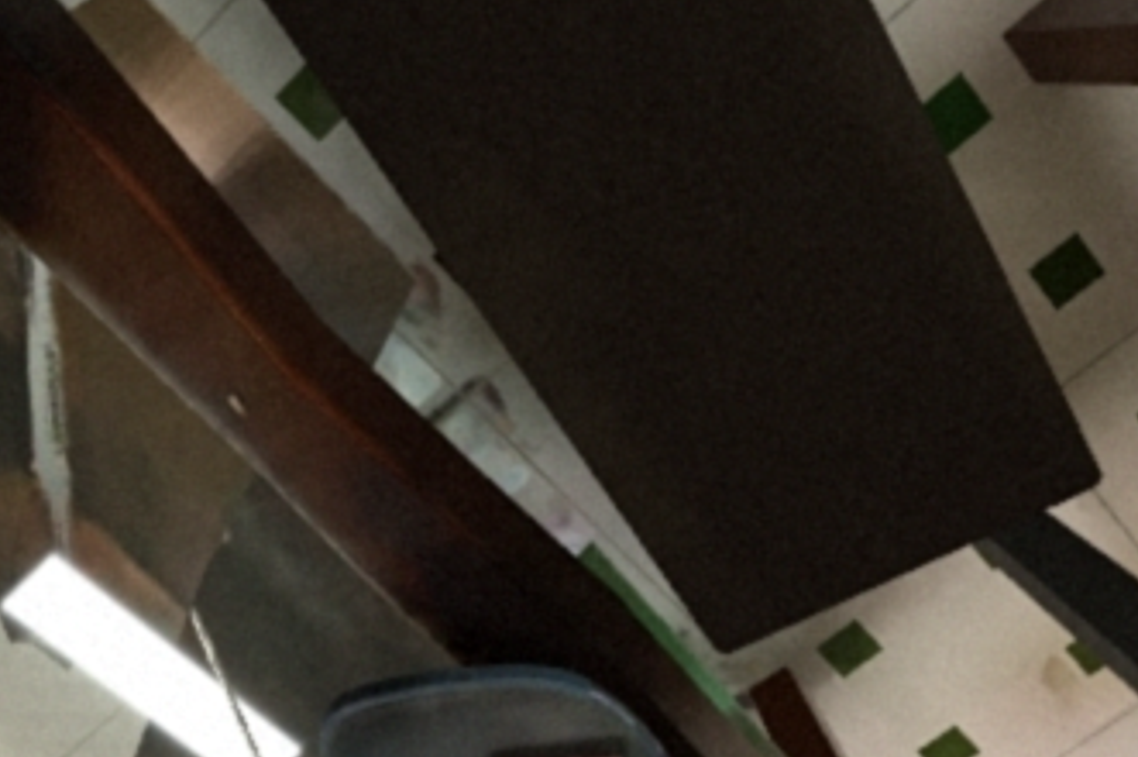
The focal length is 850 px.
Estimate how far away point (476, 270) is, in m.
0.366
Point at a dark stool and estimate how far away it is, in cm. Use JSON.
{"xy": [747, 393], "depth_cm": 38.6}
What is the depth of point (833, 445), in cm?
39.5
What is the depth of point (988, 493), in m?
0.404
